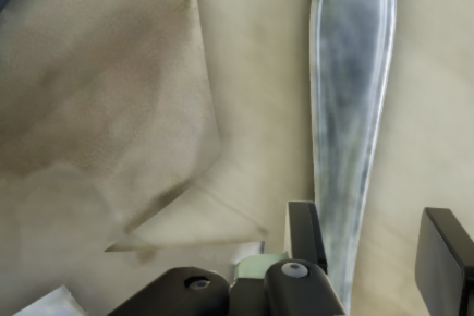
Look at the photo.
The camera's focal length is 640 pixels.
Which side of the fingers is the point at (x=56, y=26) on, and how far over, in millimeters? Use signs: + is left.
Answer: 82
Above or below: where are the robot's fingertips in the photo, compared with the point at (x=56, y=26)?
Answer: below
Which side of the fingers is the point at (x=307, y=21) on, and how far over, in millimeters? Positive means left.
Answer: 14
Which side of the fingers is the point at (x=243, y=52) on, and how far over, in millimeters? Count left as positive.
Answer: 32
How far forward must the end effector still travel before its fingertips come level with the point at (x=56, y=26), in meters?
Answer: 0.021
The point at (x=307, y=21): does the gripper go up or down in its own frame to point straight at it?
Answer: up
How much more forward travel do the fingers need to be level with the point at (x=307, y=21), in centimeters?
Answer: 2.7
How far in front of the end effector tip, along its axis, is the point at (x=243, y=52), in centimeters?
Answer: 2.6
